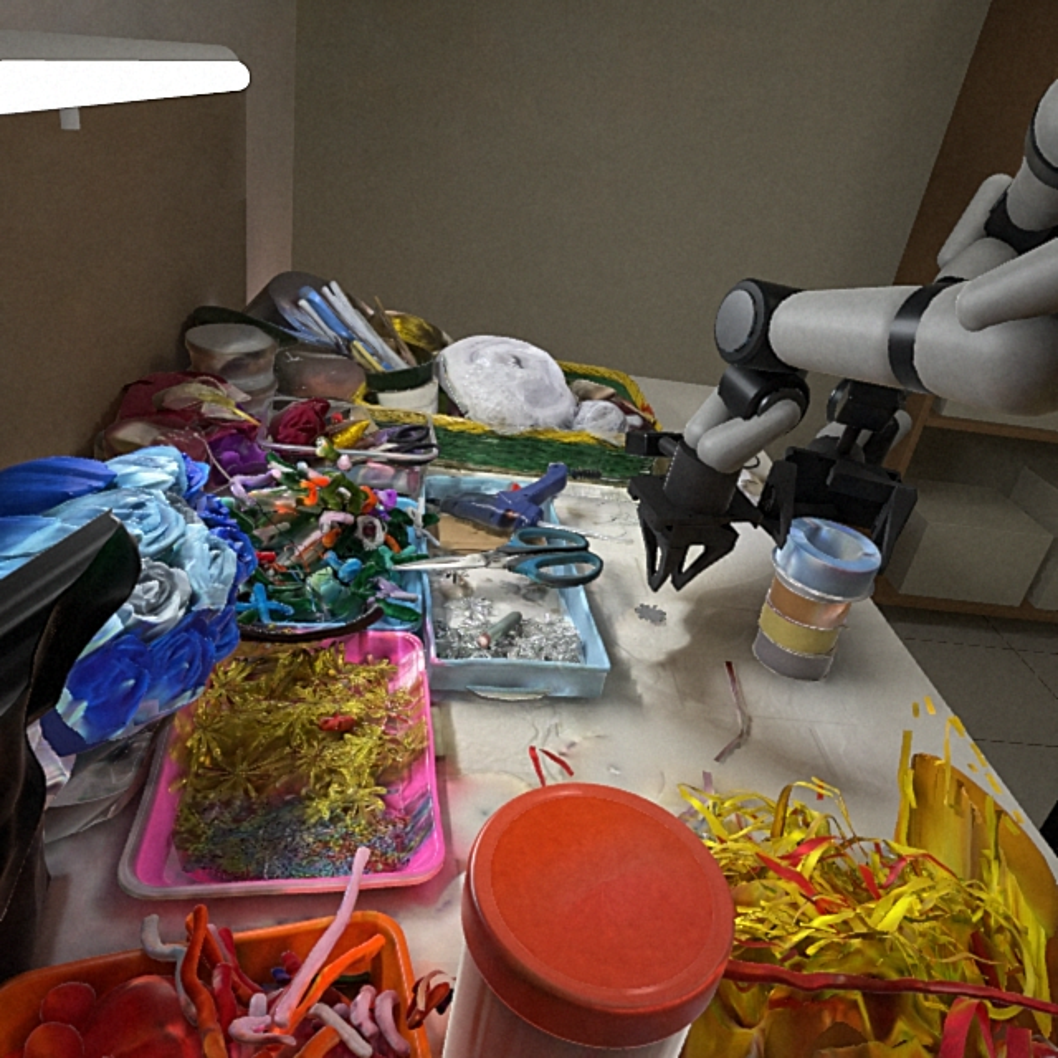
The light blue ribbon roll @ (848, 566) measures 73 mm across.
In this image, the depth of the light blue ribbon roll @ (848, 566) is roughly 677 mm.
